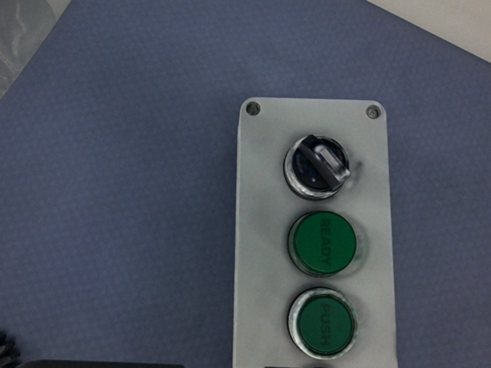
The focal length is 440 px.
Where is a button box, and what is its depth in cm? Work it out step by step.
Pixel: (284, 303)
Edges: (234, 232), (391, 232)
Apparent size = 391 − 234 = 157 px
Physical size ≈ 7.1 cm
Distance = focal length × physical size ÷ apparent size = 440 × 7.1 ÷ 157 = 19.9 cm
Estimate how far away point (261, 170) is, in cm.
20.5
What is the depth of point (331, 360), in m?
0.190
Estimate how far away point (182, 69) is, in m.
0.286
